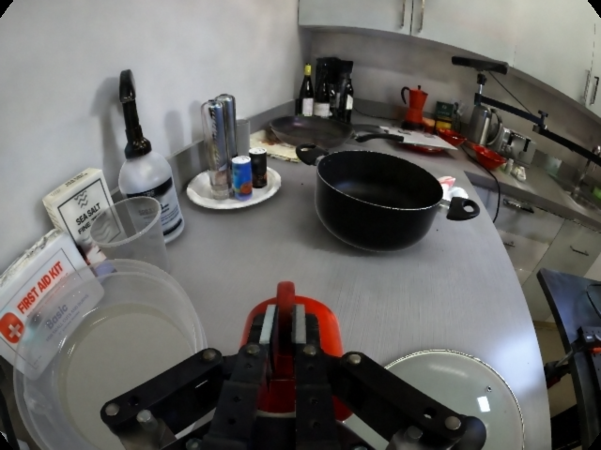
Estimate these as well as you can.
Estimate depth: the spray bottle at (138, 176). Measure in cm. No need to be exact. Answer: 33 centimetres
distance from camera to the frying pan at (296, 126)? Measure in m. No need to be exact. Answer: 0.99 metres
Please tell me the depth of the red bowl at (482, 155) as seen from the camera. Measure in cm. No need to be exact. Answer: 83 centimetres
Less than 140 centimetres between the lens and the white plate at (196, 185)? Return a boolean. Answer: true
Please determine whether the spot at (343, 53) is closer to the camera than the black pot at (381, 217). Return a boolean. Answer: false
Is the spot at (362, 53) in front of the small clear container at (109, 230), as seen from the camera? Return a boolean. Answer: false
